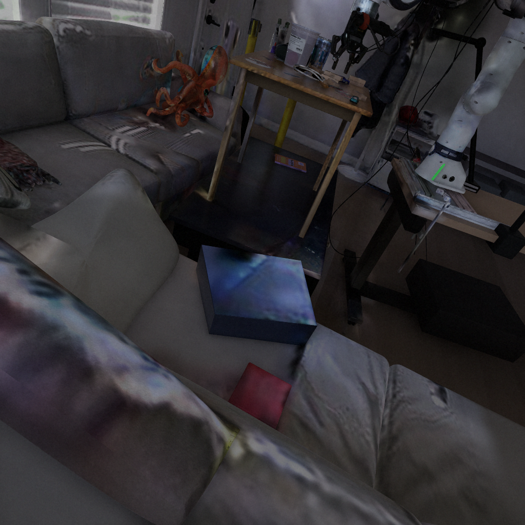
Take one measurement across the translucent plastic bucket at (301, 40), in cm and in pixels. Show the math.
Real size ≈ 9.6 cm
Edge pixels: (288, 43), (311, 52)
Size in pixels = √((311 − 288)² + (52 − 43)²) = 25 px
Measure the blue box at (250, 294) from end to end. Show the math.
Real size ≈ 34.0 cm
Edge pixels: (199, 288), (311, 302)
Size in pixels = √((311 − 199)² + (302 − 288)²) = 113 px
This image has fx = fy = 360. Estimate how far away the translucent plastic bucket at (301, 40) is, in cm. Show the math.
Distance from the camera = focal length × real size ÷ size in pixels = 360 × 9.6 ÷ 25 = 138.2 cm
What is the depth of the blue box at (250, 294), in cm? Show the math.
Distance from the camera = focal length × real size ÷ size in pixels = 360 × 34.0 ÷ 113 = 108.3 cm
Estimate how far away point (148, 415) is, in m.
0.414
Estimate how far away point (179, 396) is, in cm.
47.3
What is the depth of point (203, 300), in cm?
106.7
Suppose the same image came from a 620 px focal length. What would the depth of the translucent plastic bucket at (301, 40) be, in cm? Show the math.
Distance from the camera = focal length × real size ÷ size in pixels = 620 × 9.6 ÷ 25 = 238.1 cm
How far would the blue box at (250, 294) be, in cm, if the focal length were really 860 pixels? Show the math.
Distance from the camera = focal length × real size ÷ size in pixels = 860 × 34.0 ÷ 113 = 258.8 cm
